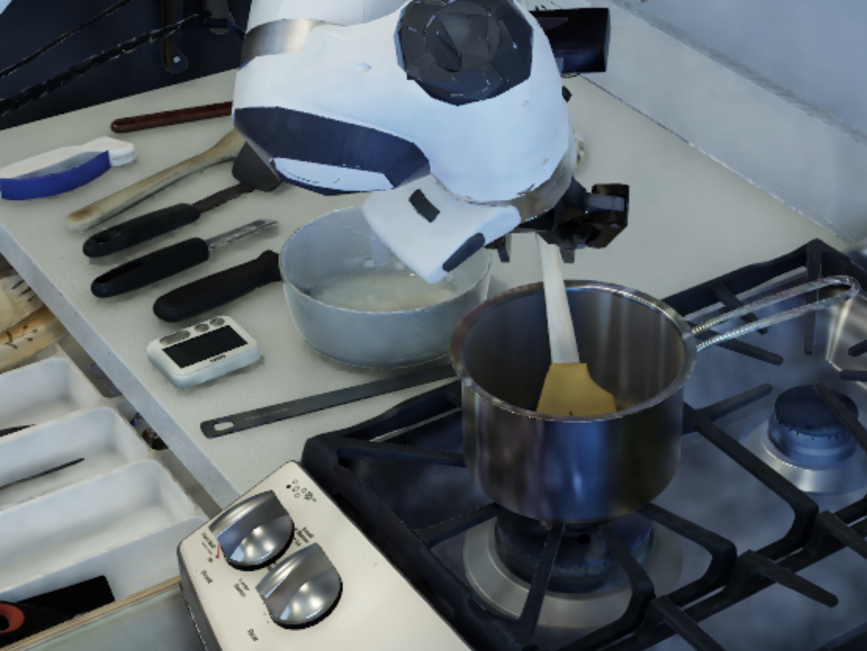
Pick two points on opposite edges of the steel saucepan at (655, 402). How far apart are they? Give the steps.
Actual size ≈ 14.4 cm
Endpoints: (653, 297), (657, 497)
Apparent size = √((657 - 653)² + (497 - 297)²) = 200 px
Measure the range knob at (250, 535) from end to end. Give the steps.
Actual size ≈ 5.2 cm
Endpoints: (222, 550), (289, 515)
Apparent size = √((289 - 222)² + (550 - 515)²) = 76 px
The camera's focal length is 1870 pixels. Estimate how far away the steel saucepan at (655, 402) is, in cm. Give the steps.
Depth = focal length × actual size / apparent size = 1870 × 14.4 / 200 = 134.6 cm
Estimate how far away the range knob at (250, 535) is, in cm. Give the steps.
Depth = focal length × actual size / apparent size = 1870 × 5.2 / 76 = 127.9 cm
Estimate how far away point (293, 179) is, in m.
1.032
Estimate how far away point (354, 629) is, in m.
1.235
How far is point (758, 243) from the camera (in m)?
1.701
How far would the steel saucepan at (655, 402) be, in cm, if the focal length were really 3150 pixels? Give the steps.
Depth = focal length × actual size / apparent size = 3150 × 14.4 / 200 = 226.8 cm
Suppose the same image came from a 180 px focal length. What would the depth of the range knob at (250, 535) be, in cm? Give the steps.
Depth = focal length × actual size / apparent size = 180 × 5.2 / 76 = 12.3 cm
